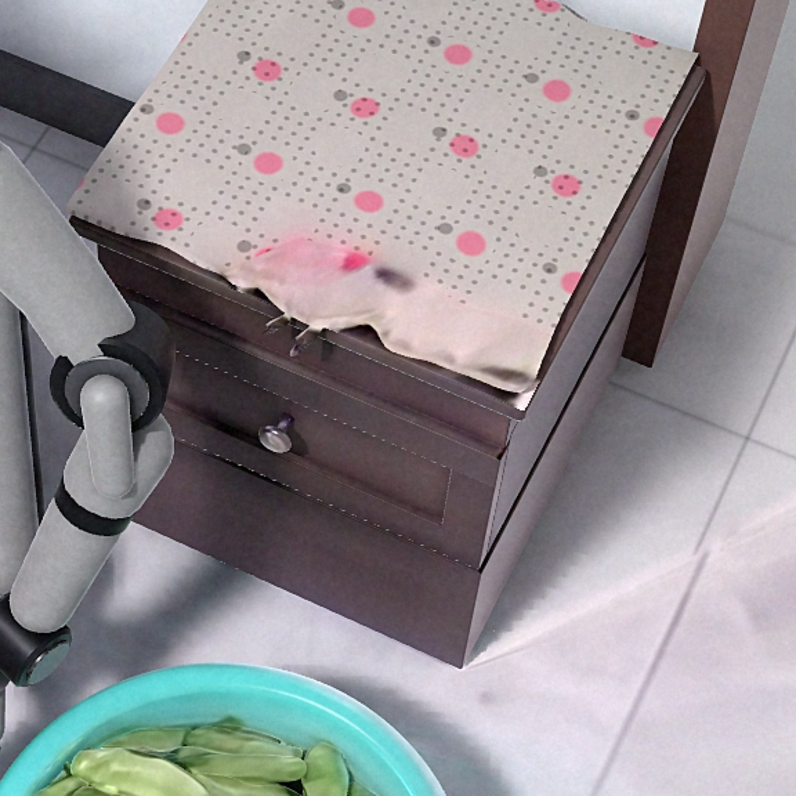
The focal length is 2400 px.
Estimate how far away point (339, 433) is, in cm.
200.3
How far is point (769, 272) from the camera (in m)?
2.46
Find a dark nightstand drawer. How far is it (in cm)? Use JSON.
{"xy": [451, 503], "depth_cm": 199.0}
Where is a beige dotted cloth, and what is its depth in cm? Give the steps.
Position in the image: (290, 118)
Edge pixels: (178, 45), (592, 253)
Span in the image = √((592 − 178)² + (253 − 45)²) = 463 px
Actual span ≈ 39.5 cm
Distance from the camera = focal length × actual span / span in the image = 2400 × 39.5 / 463 = 204.8 cm
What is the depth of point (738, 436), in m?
2.35
